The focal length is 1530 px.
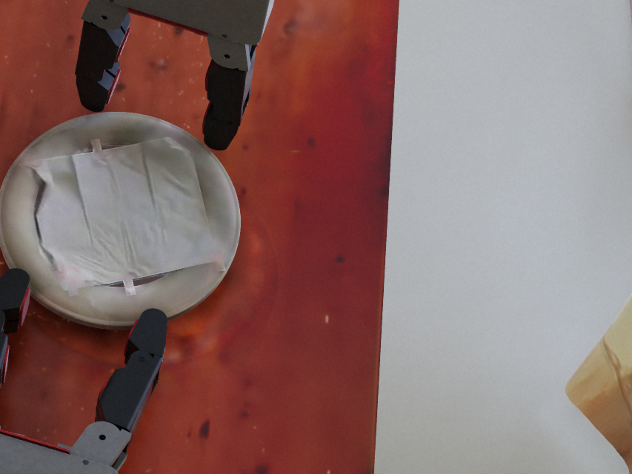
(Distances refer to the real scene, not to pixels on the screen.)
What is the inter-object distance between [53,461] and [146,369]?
134 millimetres

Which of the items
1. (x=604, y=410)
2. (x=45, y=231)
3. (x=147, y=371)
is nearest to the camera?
(x=147, y=371)

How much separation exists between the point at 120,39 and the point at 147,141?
0.125 meters

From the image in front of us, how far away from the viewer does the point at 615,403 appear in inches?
86.72

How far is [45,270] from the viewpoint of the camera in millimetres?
1484

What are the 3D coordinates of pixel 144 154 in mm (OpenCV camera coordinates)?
(-175, -84, 1562)

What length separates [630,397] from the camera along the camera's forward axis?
2.161 m

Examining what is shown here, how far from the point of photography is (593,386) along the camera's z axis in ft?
7.315

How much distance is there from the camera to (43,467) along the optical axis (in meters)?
1.315

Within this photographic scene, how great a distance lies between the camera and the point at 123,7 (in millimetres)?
1426

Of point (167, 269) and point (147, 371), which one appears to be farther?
point (167, 269)

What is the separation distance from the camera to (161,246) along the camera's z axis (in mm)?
1519

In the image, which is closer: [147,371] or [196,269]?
[147,371]

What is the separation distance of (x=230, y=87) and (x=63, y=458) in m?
0.397

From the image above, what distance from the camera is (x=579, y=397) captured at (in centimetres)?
227.3

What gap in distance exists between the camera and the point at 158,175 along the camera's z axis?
5.100ft

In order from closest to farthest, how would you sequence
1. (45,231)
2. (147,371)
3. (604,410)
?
(147,371) < (45,231) < (604,410)

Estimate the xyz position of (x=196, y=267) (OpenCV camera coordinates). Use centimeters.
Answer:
(-11.7, 3.0, 151.0)

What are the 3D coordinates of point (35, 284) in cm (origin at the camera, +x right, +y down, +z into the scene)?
(-27.0, 4.5, 147.9)

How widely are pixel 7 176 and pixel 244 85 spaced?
25.7 cm

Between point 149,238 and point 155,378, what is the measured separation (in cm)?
15.2
